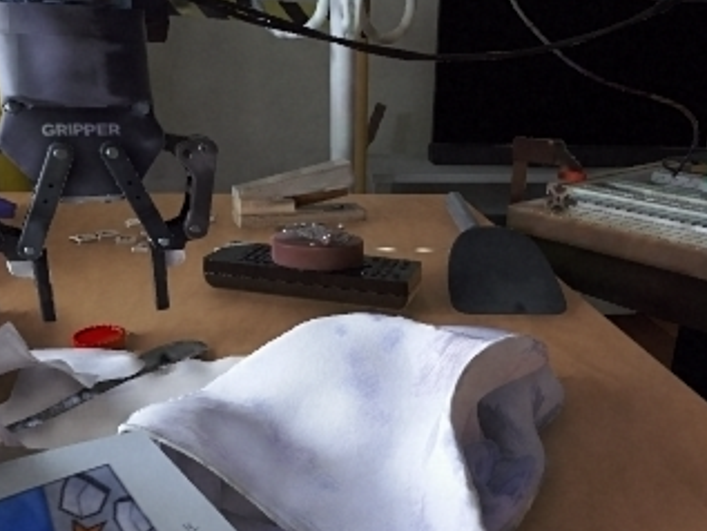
Determine the distance from the spot at 21,179 to the spatula @ 511,257. Answer in m. A rough figure will do.
About 1.16 m.
Compute the depth of the spatula @ 511,257 in camera coordinates. Answer in m. A rough figure will do.
About 0.57 m.
depth from camera for the black remote @ 230,262
Answer in m. A rough figure will do.
About 0.54 m.
What's the distance from my viewpoint to the stapler @ 324,179? Answer in m. A rough figure will do.
About 0.75 m.
please estimate depth for the spot at 683,378
Answer in m. A rough figure will do.
About 0.80 m.
